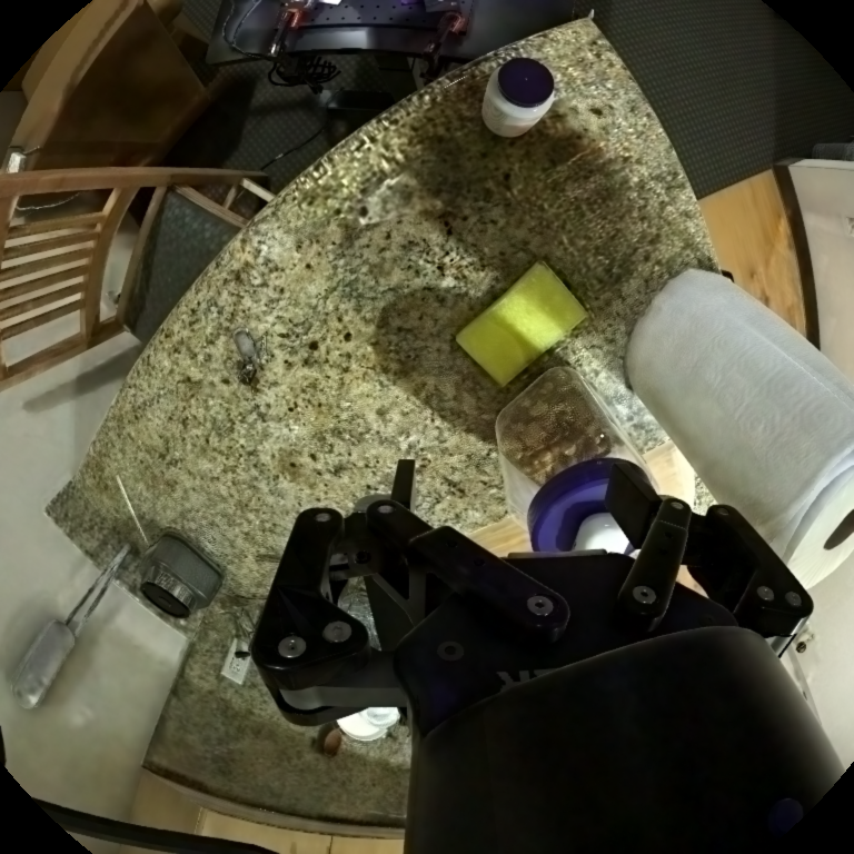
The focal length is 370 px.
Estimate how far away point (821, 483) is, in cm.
11.7
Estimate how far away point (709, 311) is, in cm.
24.9
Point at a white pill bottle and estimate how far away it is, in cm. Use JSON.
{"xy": [497, 107], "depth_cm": 19.5}
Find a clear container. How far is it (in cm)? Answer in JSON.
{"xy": [534, 427], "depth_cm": 33.4}
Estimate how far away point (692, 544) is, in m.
0.10
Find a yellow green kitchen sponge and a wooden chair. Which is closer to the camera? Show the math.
Yellow green kitchen sponge: pixel (500, 331), depth ≈ 35.1 cm
Wooden chair: pixel (179, 257), depth ≈ 63.0 cm
Comparison: 35.1 < 63.0
Closer: yellow green kitchen sponge
